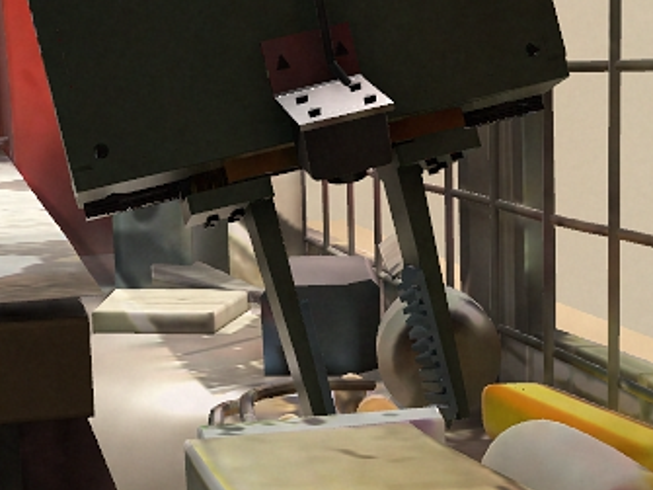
Query: Q: distance between the small wood block @ column 203, row 313 and the surface at column 316, row 120? A rough figure will do.
Result: 0.31 metres.
Query: What's the range from the camera to the surface at column 340, row 373? A rough figure will do.
Result: 0.61 metres.
Query: Range to the surface at column 168, row 102? A rough figure will do.
Result: 0.44 metres.
Query: How far away does the small wood block @ column 203, row 313 sit from the point where this was shot? A rough figure will do.
Result: 0.71 metres.
